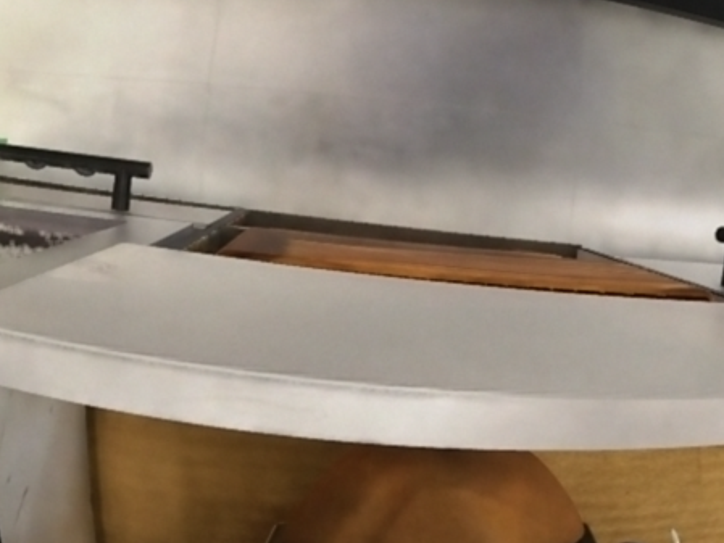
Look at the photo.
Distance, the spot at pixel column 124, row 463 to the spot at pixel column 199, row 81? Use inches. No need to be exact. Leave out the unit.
21
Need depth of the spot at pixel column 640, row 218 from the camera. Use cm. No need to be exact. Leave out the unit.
70
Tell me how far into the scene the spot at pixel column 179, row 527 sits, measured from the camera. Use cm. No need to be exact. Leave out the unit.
21
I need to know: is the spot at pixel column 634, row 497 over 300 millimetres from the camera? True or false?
False.
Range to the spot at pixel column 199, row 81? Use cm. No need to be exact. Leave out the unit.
66
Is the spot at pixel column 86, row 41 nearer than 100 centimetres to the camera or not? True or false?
True.
